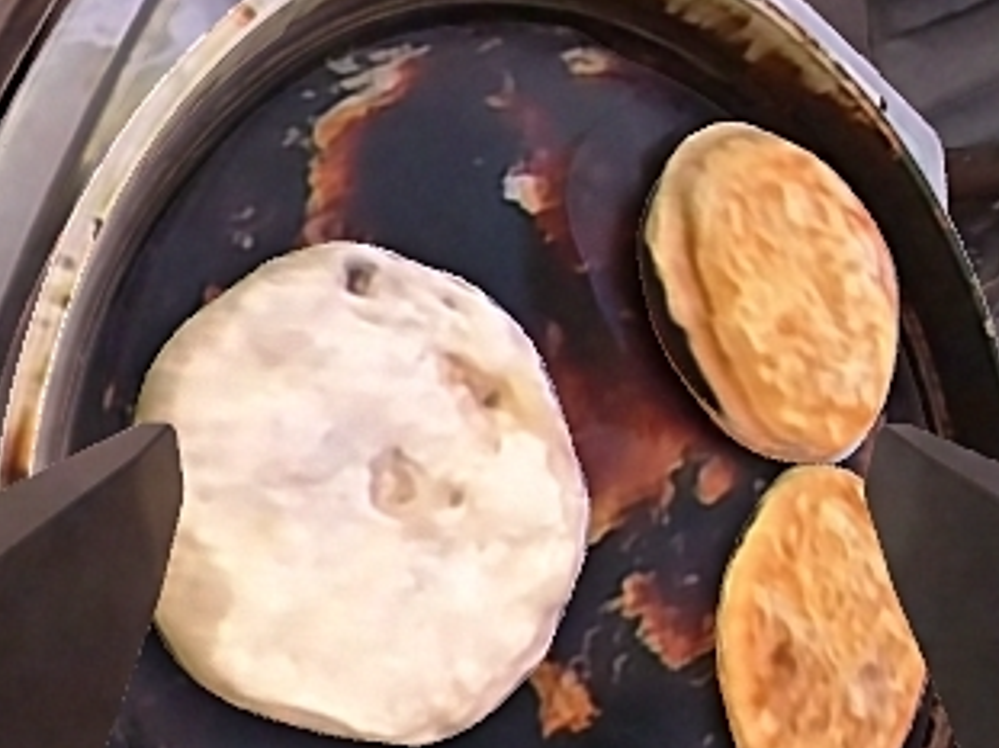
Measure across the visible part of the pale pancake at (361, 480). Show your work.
Physical size ~ 16.9 cm
Edges: (338, 244), (387, 741)
Size in the image = sqrt((387 - 338)**2 + (741 - 244)**2) = 499 px
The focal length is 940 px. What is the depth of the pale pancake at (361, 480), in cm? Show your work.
Depth = focal length * physical size / size in the image = 940 * 16.9 / 499 = 31.8 cm
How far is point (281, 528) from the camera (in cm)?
29.2
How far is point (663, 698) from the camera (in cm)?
37.5
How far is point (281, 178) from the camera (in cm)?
32.9
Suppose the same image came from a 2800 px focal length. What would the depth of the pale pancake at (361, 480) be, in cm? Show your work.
Depth = focal length * physical size / size in the image = 2800 * 16.9 / 499 = 94.8 cm
